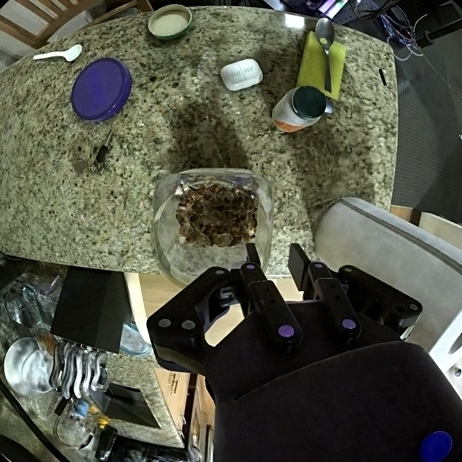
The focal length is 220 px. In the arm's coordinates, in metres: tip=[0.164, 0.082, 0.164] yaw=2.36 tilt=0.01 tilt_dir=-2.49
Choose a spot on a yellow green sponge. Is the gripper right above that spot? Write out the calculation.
Yellow green sponge: at (313, 71)
Going straight down, the gripper lands at: (253, 212)
Offset right in the picture ≈ 0.093 m
Offset up in the picture ≈ 0.225 m
Picture right, in the arm's axes = (cos(yaw), sin(yaw)) = (cos(2.36), sin(2.36)) = (-0.710, 0.704)
Picture up, in the arm's axes = (-sin(yaw), cos(yaw)) = (-0.704, -0.710)
Move = offset right * picture right + offset up * picture up = 0.093 * (-0.710, 0.704) + 0.225 * (-0.704, -0.710) = (-0.224, -0.094) m
New position = tip + move = (0.164, 0.082) + (-0.224, -0.094) = (-0.060, -0.012) m
Length of the move = sqrt((-0.224)^2 + (-0.094)^2) = 0.243 m
Lined up (within 0.02 m)? 0.243 >= 0.02, so no
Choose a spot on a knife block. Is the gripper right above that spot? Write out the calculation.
Knife block: at (85, 319)
Going straight down, the gripper lands at: (253, 212)
Offset right in the picture ≈ -0.325 m
Offset up in the picture ≈ -0.219 m
Picture right, in the arm's axes = (cos(yaw), sin(yaw)) = (cos(2.36), sin(2.36)) = (-0.710, 0.704)
Picture up, in the arm's axes = (-sin(yaw), cos(yaw)) = (-0.704, -0.710)
Move = offset right * picture right + offset up * picture up = -0.325 * (-0.710, 0.704) + (-0.219) * (-0.704, -0.710) = (0.385, -0.073) m
New position = tip + move = (0.164, 0.082) + (0.385, -0.073) = (0.549, 0.009) m
Length of the move = sqrt(0.385^2 + (-0.073)^2) = 0.392 m
Lined up (within 0.02 m)? 0.392 >= 0.02, so no
